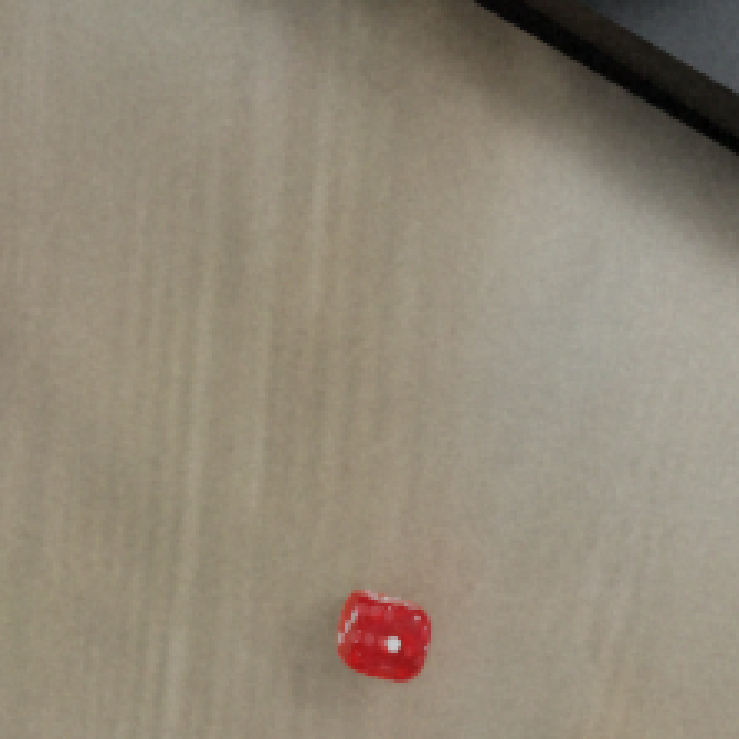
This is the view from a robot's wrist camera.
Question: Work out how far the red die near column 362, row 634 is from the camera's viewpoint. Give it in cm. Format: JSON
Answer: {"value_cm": 11.8}

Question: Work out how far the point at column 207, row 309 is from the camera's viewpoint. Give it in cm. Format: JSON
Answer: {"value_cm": 13.3}

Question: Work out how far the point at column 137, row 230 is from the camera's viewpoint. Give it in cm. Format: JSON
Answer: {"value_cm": 13.1}

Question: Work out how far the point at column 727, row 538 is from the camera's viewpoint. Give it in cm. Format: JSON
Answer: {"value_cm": 15.8}

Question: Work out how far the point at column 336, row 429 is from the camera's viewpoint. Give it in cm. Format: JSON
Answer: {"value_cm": 13.7}

